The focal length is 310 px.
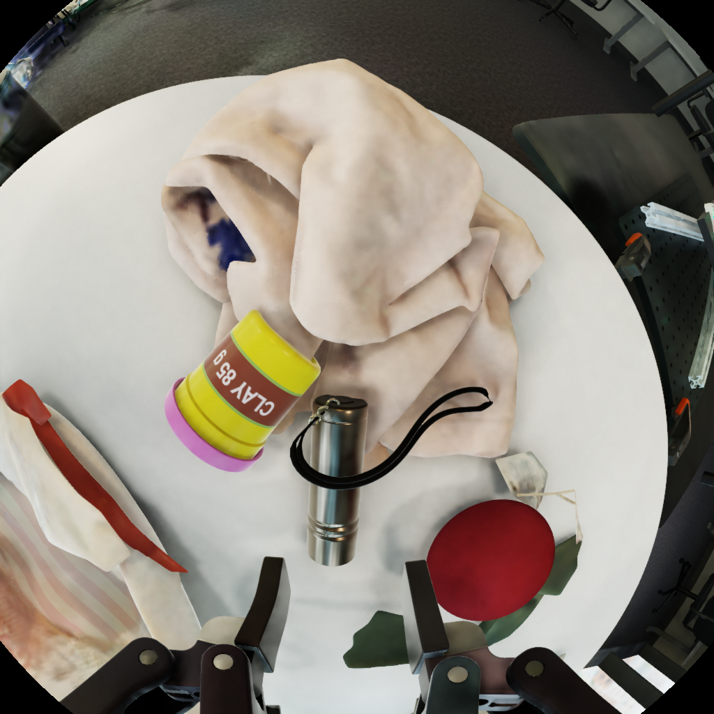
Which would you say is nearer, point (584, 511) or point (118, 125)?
point (118, 125)

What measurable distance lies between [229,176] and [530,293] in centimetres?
18.5

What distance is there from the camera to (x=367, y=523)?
0.545ft

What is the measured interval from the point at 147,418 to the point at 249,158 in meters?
0.14

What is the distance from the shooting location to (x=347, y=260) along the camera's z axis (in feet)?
0.33

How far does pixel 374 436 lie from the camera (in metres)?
0.15

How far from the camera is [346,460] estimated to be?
0.428 feet

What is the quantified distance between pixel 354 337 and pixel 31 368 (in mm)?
226

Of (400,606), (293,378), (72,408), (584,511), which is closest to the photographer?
(293,378)

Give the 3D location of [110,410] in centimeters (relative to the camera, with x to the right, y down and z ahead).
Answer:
(-14.6, 3.2, 14.5)

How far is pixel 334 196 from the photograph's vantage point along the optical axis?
9.1 centimetres

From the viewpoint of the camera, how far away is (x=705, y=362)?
0.774 feet

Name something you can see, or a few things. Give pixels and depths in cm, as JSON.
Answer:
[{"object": "red toy plant", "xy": [470, 574], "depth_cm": 11.3}, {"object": "yellow container", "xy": [257, 373], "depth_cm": 10.7}]

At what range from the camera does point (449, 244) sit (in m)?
0.12

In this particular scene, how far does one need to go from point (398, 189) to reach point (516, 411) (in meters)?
0.15

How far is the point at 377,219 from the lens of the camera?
9.9 cm

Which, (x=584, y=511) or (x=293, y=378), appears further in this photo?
(x=584, y=511)

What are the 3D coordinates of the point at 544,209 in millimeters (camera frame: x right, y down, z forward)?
(140, -110, 187)
